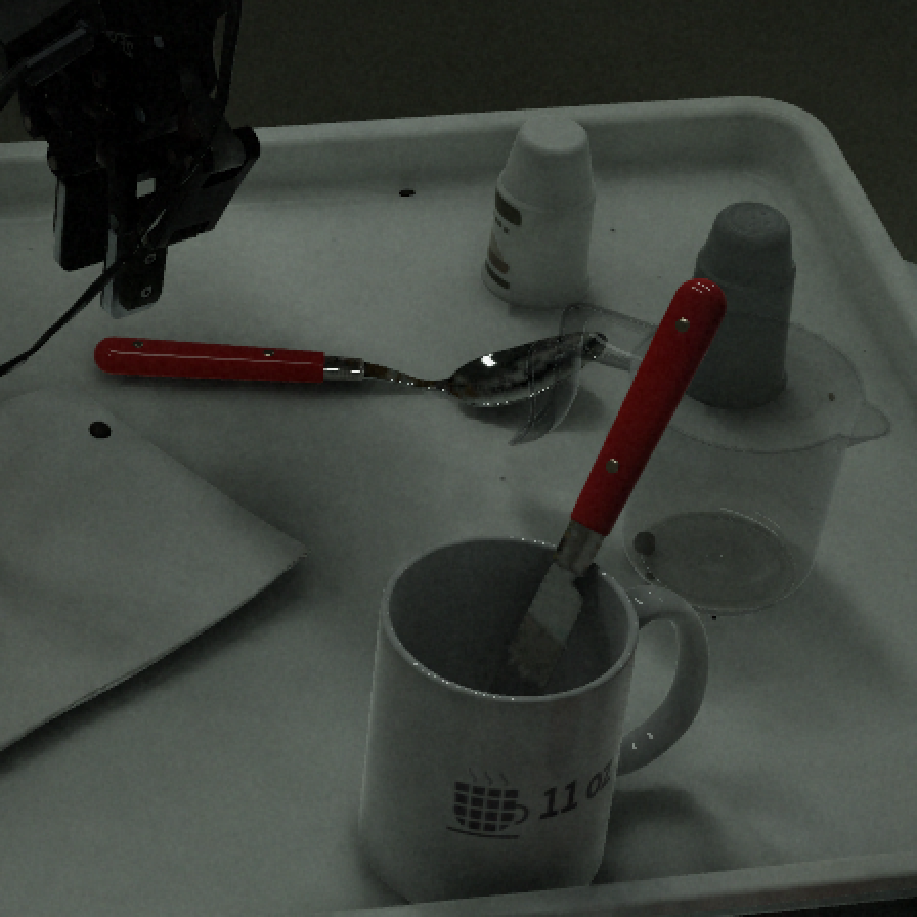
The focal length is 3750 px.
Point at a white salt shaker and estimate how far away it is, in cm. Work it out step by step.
Location: (541, 265)
Opposite edges: (533, 308), (547, 114)
Apparent size = sqrt((547 - 533)**2 + (308 - 114)**2) = 195 px
Physical size ~ 7.6 cm
Depth = focal length * physical size / apparent size = 3750 * 7.6 / 195 = 146.2 cm
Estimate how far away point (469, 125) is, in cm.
152.0
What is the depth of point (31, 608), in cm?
129.2
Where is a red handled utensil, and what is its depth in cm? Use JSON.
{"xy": [590, 522], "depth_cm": 118.3}
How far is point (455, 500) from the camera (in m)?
1.366
